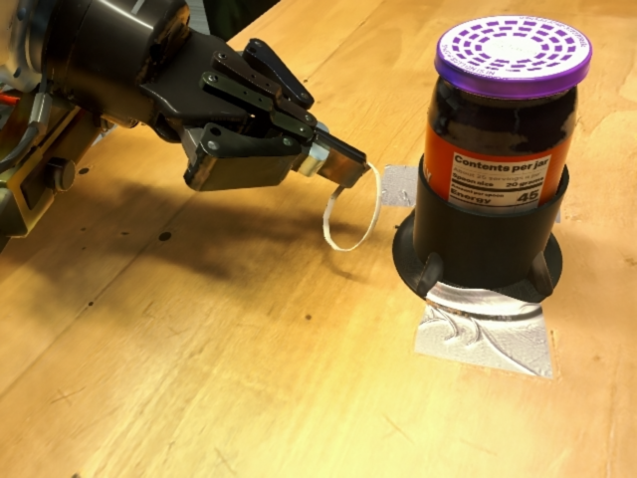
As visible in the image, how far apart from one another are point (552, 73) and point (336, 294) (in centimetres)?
16.8

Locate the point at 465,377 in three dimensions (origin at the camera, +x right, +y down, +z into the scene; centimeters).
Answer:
(7.7, 7.2, 25.6)

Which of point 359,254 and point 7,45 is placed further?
point 359,254

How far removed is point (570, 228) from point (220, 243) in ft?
0.776

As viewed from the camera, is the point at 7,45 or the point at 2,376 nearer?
the point at 7,45

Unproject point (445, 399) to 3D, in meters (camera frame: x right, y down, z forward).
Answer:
(0.064, 0.082, 0.249)

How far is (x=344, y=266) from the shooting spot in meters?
0.320

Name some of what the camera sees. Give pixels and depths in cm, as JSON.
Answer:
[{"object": "black round holder", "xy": [484, 255], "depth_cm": 26.3}, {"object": "rubber band", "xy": [375, 216], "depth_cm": 28.2}, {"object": "dark jar", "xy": [504, 145], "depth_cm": 21.9}]

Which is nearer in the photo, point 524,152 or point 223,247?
point 524,152

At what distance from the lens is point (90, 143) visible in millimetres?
327

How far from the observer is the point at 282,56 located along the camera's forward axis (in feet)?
1.806

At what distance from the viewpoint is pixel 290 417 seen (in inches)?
9.89

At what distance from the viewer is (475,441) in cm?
23.3

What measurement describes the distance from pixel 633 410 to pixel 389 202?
19.2 cm

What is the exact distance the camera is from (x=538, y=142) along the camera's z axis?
0.218 m

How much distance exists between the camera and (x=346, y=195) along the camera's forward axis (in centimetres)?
36.9

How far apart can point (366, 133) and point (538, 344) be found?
230 mm

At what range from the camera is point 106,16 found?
22.4 centimetres
